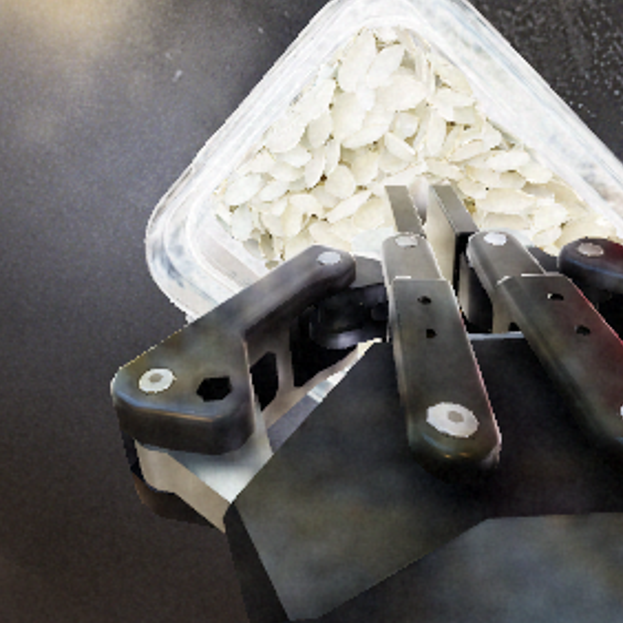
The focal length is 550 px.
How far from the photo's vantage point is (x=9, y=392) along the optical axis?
32.6cm

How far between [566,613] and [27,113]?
26.0 centimetres

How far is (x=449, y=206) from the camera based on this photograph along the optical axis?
14.7cm

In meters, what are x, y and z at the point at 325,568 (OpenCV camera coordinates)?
(0.001, 0.028, 0.067)

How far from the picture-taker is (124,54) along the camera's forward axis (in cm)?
21.3

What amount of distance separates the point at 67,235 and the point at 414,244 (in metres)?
0.20

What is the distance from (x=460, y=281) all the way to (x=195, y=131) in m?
0.15

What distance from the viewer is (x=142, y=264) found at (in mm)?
274

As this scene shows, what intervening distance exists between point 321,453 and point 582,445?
36mm

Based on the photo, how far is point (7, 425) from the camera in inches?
13.44

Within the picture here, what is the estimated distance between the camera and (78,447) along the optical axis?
352 mm

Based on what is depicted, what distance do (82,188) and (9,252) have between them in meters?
0.06

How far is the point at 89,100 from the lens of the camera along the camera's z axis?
0.22 metres

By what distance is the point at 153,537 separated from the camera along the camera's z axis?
40.3 cm

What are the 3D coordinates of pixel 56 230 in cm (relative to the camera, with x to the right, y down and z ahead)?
(-12.6, -4.2, 26.3)

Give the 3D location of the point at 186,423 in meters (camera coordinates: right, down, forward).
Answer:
(-0.019, 0.015, 0.086)

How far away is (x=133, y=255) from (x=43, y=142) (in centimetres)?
6.7

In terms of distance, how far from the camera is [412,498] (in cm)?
7.4
